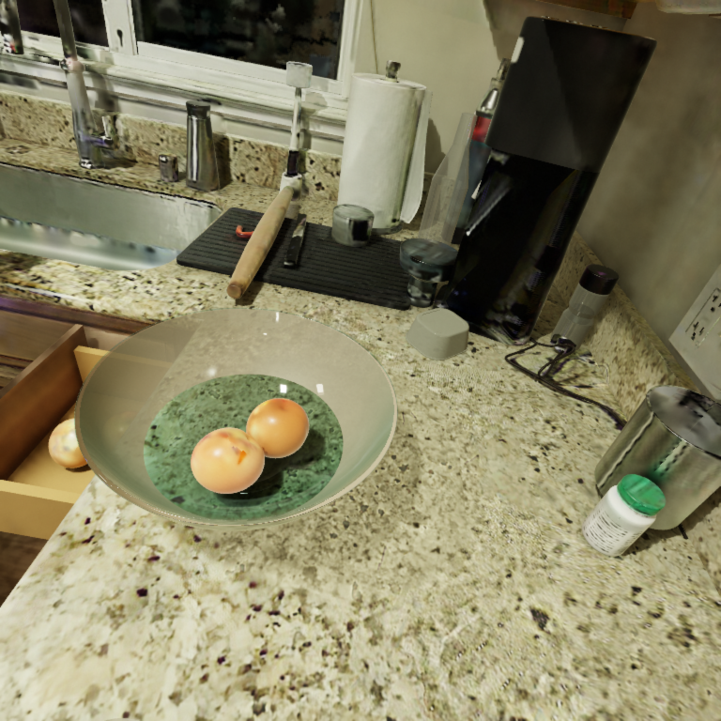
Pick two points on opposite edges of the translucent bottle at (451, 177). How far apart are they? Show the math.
Actual size ≈ 6.9 cm
Edges: (435, 173), (468, 181)
Size in pixels = sqrt((468 - 435)^2 + (181 - 173)^2) = 34 px
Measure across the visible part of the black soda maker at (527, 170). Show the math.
Actual size ≈ 14.9 cm
Edges: (490, 154), (589, 197)
Size in pixels = sqrt((589 - 490)^2 + (197 - 154)^2) = 108 px
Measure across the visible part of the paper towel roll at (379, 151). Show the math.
Actual size ≈ 18.0 cm
Edges: (342, 147), (425, 156)
Size in pixels = sqrt((425 - 342)^2 + (156 - 147)^2) = 83 px
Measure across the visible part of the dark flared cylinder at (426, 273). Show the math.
Actual size ≈ 8.2 cm
Edges: (400, 265), (446, 280)
Size in pixels = sqrt((446 - 400)^2 + (280 - 265)^2) = 48 px
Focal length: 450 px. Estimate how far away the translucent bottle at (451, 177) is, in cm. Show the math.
Distance = focal length * actual size / size in pixels = 450 * 6.9 / 34 = 91.3 cm
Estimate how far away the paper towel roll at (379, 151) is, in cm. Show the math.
Distance = focal length * actual size / size in pixels = 450 * 18.0 / 83 = 97.6 cm
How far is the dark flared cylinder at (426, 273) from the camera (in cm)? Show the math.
Distance = focal length * actual size / size in pixels = 450 * 8.2 / 48 = 76.9 cm
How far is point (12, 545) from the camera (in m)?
1.252
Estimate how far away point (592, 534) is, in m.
0.464
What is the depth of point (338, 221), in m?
0.911
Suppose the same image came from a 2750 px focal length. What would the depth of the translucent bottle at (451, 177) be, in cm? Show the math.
Distance = focal length * actual size / size in pixels = 2750 * 6.9 / 34 = 558.1 cm
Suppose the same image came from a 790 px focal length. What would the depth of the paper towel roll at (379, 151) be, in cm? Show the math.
Distance = focal length * actual size / size in pixels = 790 * 18.0 / 83 = 171.3 cm
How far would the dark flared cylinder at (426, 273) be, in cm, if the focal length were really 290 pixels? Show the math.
Distance = focal length * actual size / size in pixels = 290 * 8.2 / 48 = 49.5 cm
